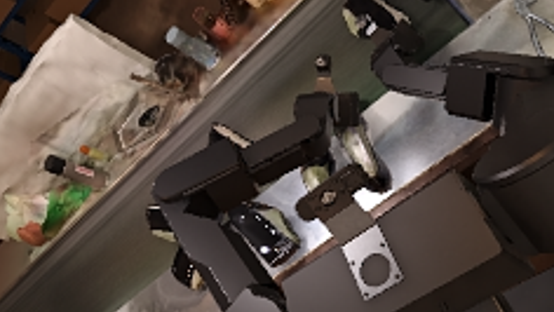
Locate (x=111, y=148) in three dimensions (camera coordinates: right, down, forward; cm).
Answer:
(-61.2, -2.3, 202.5)

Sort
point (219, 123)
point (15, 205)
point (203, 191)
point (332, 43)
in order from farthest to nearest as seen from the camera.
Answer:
point (15, 205), point (219, 123), point (332, 43), point (203, 191)

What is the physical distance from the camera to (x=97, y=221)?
6.369 ft

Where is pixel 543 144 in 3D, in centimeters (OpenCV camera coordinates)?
(25.9, -0.9, 58.0)

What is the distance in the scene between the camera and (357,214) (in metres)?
0.671

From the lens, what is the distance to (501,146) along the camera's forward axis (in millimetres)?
660

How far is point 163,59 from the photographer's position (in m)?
1.893

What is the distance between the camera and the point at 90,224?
1965 mm

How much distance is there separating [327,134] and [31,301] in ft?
5.191

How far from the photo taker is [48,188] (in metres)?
2.155

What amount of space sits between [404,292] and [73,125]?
1.628 meters

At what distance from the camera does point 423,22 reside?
1355mm

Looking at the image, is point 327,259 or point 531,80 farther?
point 531,80

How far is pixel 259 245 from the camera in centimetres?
128.6

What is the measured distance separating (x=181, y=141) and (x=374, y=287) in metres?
1.229

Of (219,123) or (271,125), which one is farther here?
(219,123)

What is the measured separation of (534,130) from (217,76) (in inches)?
49.05

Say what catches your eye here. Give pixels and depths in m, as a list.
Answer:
- black shoe (271, 242): 1.278 m
